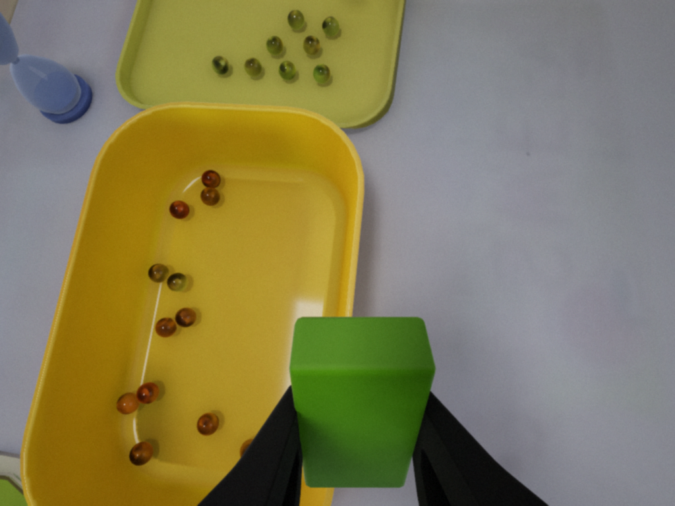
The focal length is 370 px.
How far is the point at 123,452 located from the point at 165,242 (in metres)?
0.135

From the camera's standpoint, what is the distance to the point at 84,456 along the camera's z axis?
20.6 centimetres

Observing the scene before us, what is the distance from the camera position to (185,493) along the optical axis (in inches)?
8.47

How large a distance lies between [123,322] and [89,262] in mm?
46

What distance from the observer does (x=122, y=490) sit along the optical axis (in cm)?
20.9

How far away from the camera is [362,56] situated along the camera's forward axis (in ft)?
0.910

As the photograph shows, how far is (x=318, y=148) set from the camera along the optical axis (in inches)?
9.06

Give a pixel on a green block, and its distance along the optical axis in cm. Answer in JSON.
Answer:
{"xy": [368, 428], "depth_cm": 8.4}

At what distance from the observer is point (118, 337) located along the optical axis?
0.753ft

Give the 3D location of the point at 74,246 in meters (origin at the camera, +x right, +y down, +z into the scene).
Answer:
(-0.143, -0.004, 0.199)

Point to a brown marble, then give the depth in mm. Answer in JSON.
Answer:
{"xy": [143, 453], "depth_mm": 220}

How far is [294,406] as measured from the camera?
81mm

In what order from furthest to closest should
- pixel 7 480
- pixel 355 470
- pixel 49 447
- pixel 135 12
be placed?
pixel 135 12 > pixel 7 480 > pixel 49 447 > pixel 355 470

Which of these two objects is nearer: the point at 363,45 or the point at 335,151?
the point at 335,151

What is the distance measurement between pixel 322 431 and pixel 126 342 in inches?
7.93

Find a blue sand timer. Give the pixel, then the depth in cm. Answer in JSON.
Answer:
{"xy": [53, 82], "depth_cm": 26.3}

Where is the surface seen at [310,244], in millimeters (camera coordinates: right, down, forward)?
(-19, -6, 251)

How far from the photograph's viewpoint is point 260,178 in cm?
26.4

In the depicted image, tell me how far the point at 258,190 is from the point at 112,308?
0.391 ft

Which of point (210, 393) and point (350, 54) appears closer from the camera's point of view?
point (210, 393)
